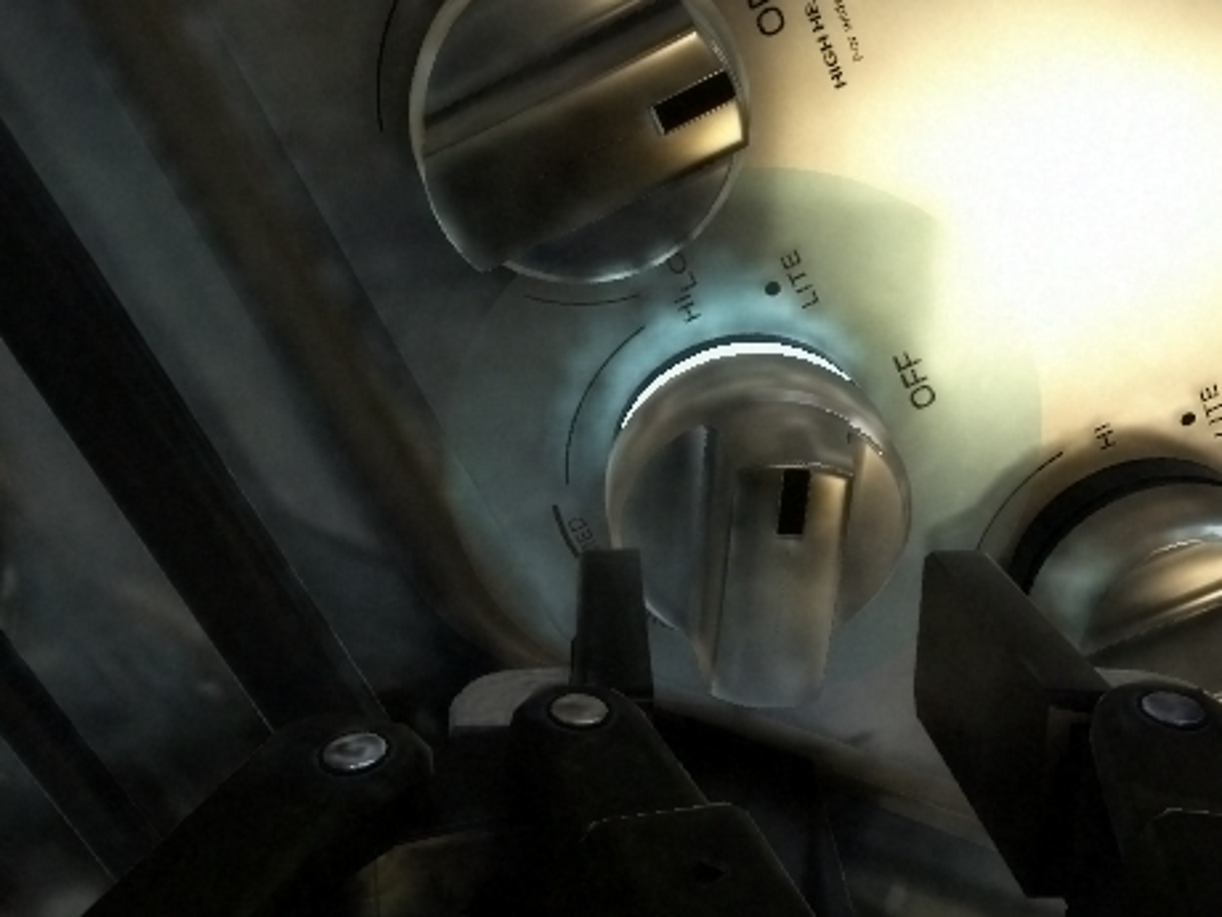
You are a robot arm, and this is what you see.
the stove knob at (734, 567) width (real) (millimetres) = 43
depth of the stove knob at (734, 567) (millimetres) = 180
